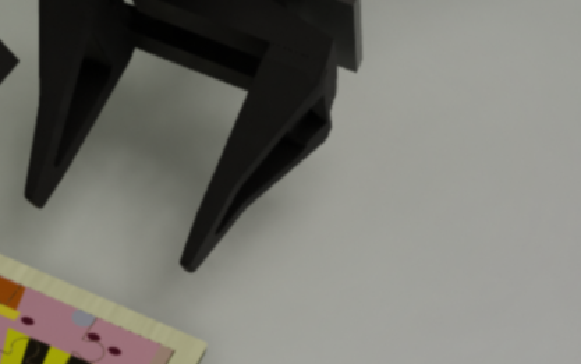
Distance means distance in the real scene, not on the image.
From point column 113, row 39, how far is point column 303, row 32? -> 7.9 cm.
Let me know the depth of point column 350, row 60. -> 46.4 cm.
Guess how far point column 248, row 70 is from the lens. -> 45.6 cm.
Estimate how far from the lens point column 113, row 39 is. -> 45.4 cm.
